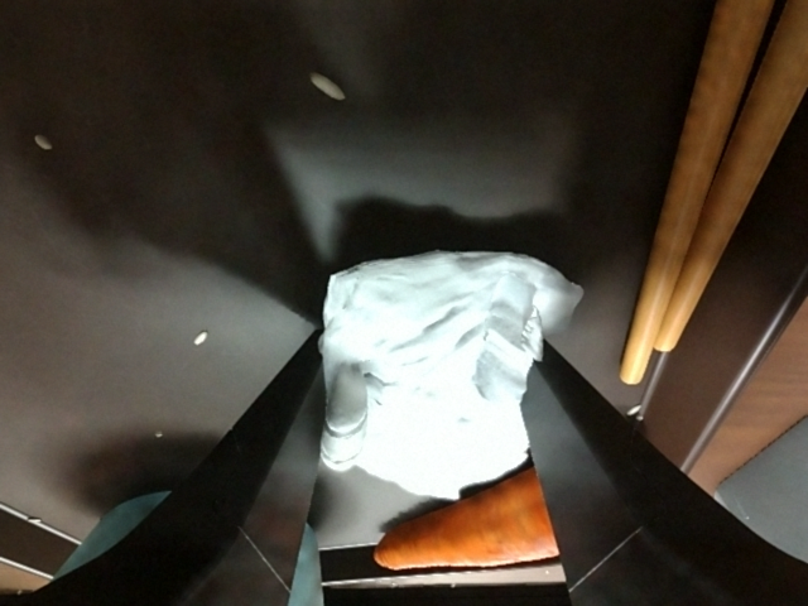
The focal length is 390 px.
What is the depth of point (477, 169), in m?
0.078
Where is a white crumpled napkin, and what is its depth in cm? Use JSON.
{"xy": [431, 322], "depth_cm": 8.7}
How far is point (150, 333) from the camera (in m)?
0.106
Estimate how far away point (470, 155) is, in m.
0.076
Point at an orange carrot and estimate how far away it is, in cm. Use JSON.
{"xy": [499, 529], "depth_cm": 15.0}
